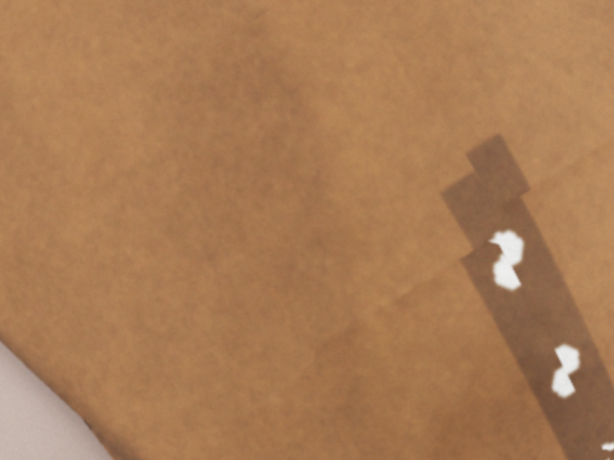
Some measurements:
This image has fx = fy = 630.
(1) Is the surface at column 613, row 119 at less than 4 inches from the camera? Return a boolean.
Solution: false
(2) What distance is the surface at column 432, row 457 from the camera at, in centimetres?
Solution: Roughly 16.1 centimetres.
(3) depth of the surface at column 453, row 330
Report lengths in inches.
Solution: Somewhere near 6.2 inches.
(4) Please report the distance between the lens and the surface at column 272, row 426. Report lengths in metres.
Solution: I'd say 0.161 metres.
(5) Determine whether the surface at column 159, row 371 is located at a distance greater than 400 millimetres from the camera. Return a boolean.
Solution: false
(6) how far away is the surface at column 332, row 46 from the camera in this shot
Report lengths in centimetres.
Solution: 15.2 centimetres, roughly.
